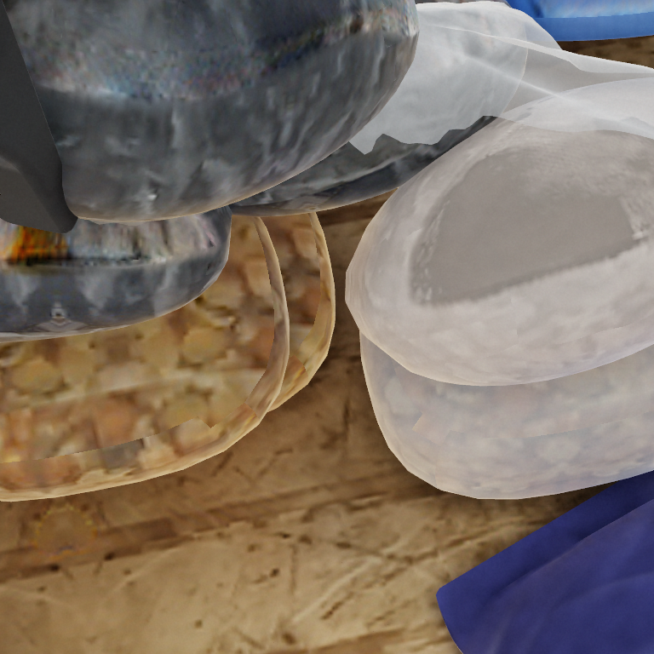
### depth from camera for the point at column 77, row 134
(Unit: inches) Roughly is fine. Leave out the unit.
13

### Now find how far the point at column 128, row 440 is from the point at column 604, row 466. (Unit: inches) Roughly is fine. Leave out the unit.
4

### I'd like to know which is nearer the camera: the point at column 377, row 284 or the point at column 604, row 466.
point at column 377, row 284

